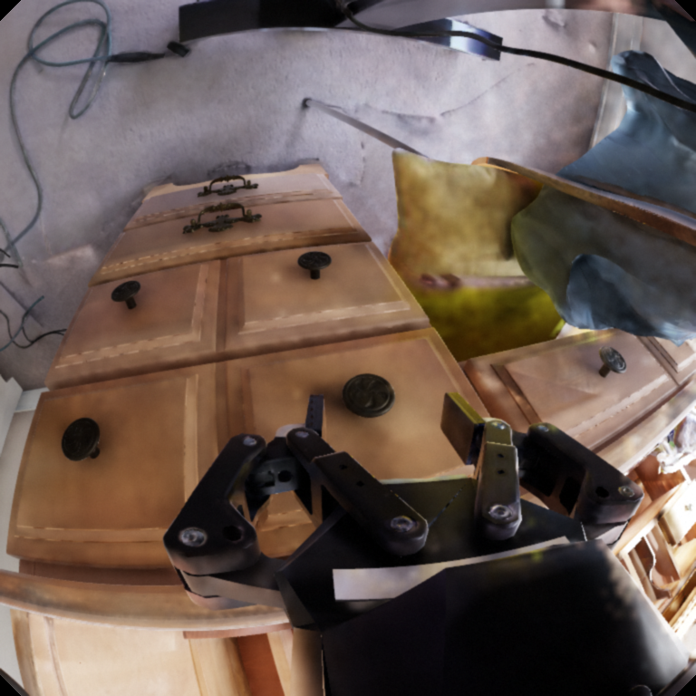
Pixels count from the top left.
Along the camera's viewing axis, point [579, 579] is 29 millimetres out.
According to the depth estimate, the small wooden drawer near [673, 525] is 385 millimetres from the camera.
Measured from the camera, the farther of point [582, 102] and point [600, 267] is point [582, 102].
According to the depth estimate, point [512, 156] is 761 millimetres from the camera.
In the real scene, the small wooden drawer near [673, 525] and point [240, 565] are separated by 871 millimetres, point to point.
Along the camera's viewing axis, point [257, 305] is 273 millimetres out.
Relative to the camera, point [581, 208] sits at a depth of 234 millimetres.
